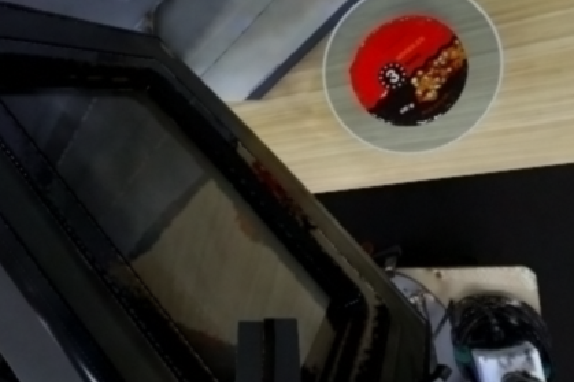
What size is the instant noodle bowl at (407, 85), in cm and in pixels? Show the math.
Real size: about 14.2 cm
Opposite edges: (357, 97), (462, 45)
Size in the image = sqrt((462 - 357)^2 + (97 - 45)^2) = 117 px
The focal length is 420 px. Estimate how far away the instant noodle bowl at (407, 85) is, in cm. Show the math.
Depth = focal length * real size / size in the image = 420 * 14.2 / 117 = 51.0 cm
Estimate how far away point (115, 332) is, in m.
0.15
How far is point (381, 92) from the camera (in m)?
0.55
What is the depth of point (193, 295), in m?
0.21
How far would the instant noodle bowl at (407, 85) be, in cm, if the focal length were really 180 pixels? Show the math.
Depth = focal length * real size / size in the image = 180 * 14.2 / 117 = 21.8 cm
